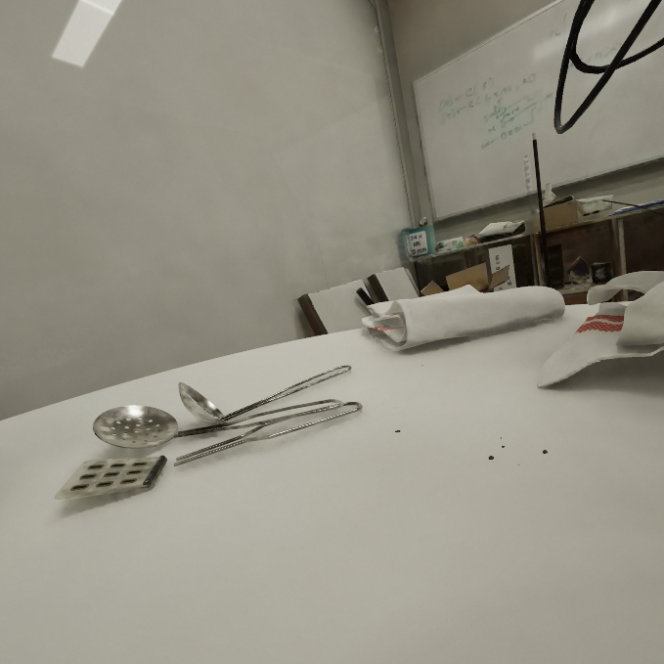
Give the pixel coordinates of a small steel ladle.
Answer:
(189,399)

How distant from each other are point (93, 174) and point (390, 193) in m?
1.58

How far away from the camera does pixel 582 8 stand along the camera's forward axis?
0.23 m

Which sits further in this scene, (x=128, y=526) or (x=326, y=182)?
(x=326, y=182)

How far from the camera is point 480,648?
64mm

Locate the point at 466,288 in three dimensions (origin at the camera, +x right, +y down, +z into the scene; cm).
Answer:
(17.6, -5.6, 42.0)

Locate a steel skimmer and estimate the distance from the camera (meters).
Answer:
(130, 412), 0.211 meters

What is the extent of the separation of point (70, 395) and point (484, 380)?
0.70m

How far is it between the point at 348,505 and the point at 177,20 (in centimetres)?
118.4

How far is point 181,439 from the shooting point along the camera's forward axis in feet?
0.65

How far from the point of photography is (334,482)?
0.12 meters

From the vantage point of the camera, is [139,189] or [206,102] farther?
[206,102]

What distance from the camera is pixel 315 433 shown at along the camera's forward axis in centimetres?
16.7

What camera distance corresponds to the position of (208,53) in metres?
0.89

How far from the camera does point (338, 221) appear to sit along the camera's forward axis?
1.39 metres

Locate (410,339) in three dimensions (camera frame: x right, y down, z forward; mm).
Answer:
(65, 7, 265)

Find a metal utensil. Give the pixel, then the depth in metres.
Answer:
(85,475), 0.154 metres

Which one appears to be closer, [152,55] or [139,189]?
[139,189]

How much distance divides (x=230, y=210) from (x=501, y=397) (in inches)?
36.18

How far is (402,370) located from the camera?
23.5 centimetres
